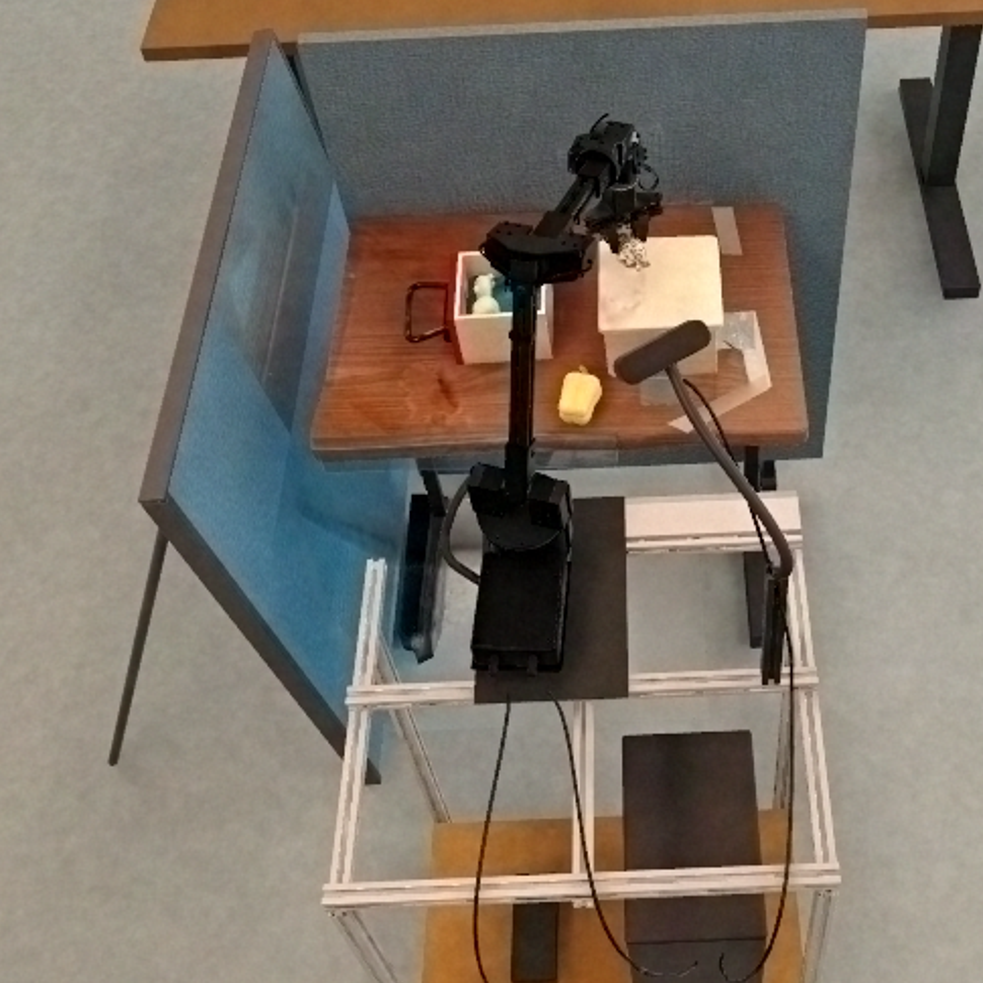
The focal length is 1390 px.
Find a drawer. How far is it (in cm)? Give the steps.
Location: (467, 335)
Endpoints: (458, 253), (458, 364)
Size in pixels = 364 − 253 = 111 px
True size ≈ 14.2 cm
Depth = focal length × true size / size in pixels = 1390 × 14.2 / 111 = 177.8 cm
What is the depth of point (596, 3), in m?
2.225
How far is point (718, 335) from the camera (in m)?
1.786
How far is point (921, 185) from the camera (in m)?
2.961
